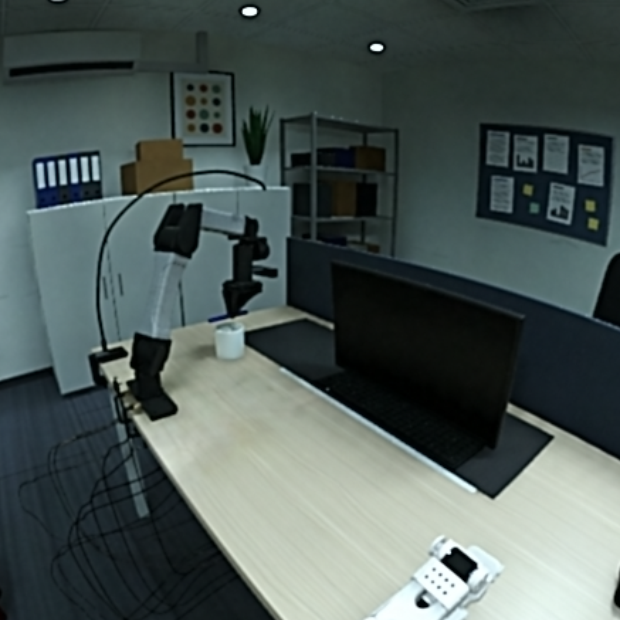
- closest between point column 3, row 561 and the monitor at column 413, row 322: the monitor at column 413, row 322
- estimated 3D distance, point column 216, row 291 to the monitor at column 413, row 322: 214.6 cm
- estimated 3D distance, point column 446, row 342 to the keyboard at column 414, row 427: 19.2 cm
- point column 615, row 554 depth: 49.2 cm
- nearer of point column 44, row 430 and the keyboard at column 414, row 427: the keyboard at column 414, row 427
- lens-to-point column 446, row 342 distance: 80.0 cm
